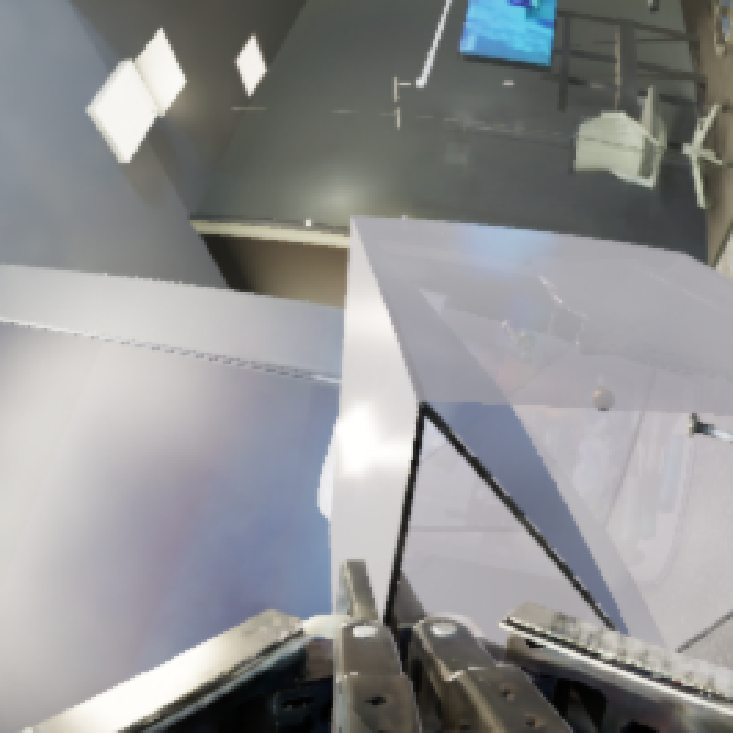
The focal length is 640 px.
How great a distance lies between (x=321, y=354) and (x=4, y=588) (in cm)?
53.8

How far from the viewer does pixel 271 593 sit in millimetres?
690

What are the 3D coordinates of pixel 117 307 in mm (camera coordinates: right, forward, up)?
(-374, 916, 95)

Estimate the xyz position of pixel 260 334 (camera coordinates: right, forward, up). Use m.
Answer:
(-0.142, 0.854, 0.043)

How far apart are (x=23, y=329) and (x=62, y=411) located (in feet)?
0.631

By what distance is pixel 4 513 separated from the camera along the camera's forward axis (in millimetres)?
778

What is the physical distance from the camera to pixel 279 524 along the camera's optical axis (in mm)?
727

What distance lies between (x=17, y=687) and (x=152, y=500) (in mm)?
316

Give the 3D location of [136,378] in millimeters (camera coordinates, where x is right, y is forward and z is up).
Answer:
(-319, 848, -14)

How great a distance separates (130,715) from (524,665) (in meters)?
0.074

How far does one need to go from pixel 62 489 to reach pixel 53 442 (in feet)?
0.249

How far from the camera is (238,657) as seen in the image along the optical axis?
95 mm

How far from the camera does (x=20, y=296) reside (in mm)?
964

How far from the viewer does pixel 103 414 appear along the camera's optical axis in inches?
32.65

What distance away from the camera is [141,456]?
2.598 ft

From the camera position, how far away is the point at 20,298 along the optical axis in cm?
96.1

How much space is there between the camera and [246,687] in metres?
0.097

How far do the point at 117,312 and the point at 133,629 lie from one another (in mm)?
471
